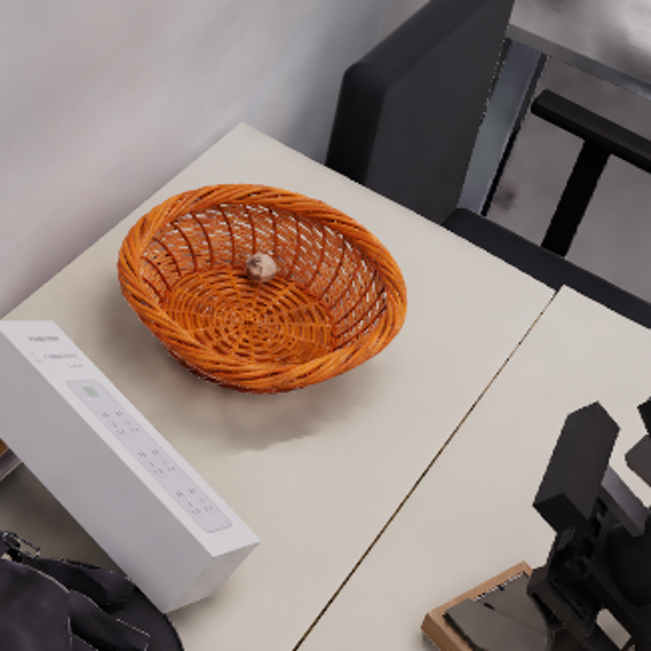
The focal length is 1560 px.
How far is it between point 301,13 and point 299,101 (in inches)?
6.76

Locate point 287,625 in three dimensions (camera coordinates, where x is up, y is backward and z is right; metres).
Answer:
(-0.250, -1.292, -0.032)

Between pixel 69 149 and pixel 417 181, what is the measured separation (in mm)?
710

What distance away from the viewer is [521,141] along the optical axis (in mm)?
2476

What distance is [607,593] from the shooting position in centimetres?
97.8

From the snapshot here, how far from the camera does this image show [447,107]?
81.64 inches

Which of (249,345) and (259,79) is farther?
(259,79)

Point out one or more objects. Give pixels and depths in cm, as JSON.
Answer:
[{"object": "wicker basket", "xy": [235, 343], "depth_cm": 152.2}, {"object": "white power strip box", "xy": [49, 377], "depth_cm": 125.1}]

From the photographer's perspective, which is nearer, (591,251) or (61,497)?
(61,497)

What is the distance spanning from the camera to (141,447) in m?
1.26

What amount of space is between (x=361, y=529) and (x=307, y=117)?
2.730 feet

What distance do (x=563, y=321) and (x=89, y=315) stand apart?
0.52m

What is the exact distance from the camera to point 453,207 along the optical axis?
234.2cm

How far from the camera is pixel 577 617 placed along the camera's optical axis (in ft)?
3.19

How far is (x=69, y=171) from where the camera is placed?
1512mm

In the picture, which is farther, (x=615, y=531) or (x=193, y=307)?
(x=193, y=307)

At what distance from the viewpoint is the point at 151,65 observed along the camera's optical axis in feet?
5.13

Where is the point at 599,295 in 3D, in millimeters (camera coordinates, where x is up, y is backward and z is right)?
(44, -2280, 401)
